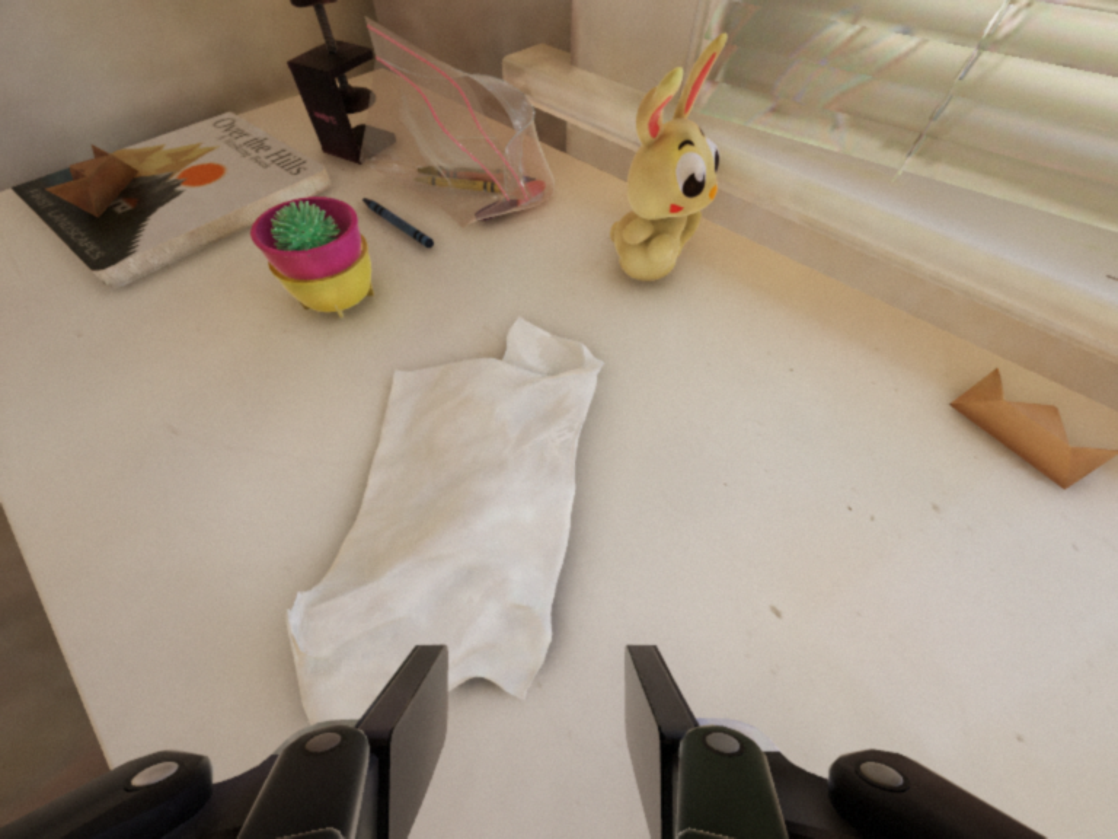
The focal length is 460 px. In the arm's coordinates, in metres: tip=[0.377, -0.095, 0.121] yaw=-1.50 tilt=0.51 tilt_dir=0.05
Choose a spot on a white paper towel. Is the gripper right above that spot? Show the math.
White paper towel: at (441, 456)
Where the gripper would land: (543, 705)
Error right in the picture ≈ -0.053 m
Error up in the picture ≈ 0.104 m
Picture right, in the arm's axes = (cos(yaw), sin(yaw)) = (cos(-1.50), sin(-1.50)) = (0.071, -0.997)
Picture up, in the arm's axes = (-sin(yaw), cos(yaw)) = (0.997, 0.071)
Move = error right × picture right + error up × picture up = -0.053 × (0.071, -0.997) + 0.104 × (0.997, 0.071) = (0.100, 0.060) m
Target = tip + move = (0.377, -0.095) + (0.100, 0.060) = (0.477, -0.035) m
Distance to move = √(0.100² + 0.060²) = 0.117 m
Lined up (within 0.02 m)? 0.117 ≥ 0.02, so no
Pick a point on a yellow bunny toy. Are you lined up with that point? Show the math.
Yellow bunny toy: at (676, 194)
Where the gripper would land: (543, 705)
Error right in the picture ≈ 0.070 m
Error up in the picture ≈ 0.245 m
Picture right, in the arm's axes = (cos(yaw), sin(yaw)) = (cos(-1.50), sin(-1.50)) = (0.071, -0.997)
Picture up, in the arm's axes = (-sin(yaw), cos(yaw)) = (0.997, 0.071)
Move = error right × picture right + error up × picture up = 0.070 × (0.071, -0.997) + 0.245 × (0.997, 0.071) = (0.249, -0.052) m
Target = tip + move = (0.377, -0.095) + (0.249, -0.052) = (0.626, -0.147) m
Distance to move = √(0.249² + (-0.052)²) = 0.254 m
Lined up (within 0.02 m)? 0.254 ≥ 0.02, so no
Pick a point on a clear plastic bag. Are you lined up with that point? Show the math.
Clear plastic bag: at (412, 133)
Where the gripper would land: (543, 705)
Error right in the picture ≈ -0.111 m
Error up in the picture ≈ 0.376 m
Picture right, in the arm's axes = (cos(yaw), sin(yaw)) = (cos(-1.50), sin(-1.50)) = (0.071, -0.997)
Picture up, in the arm's axes = (-sin(yaw), cos(yaw)) = (0.997, 0.071)
Move = error right × picture right + error up × picture up = -0.111 × (0.071, -0.997) + 0.376 × (0.997, 0.071) = (0.367, 0.137) m
Target = tip + move = (0.377, -0.095) + (0.367, 0.137) = (0.744, 0.042) m
Distance to move = √(0.367² + 0.137²) = 0.392 m
Lined up (within 0.02 m)? 0.392 ≥ 0.02, so no
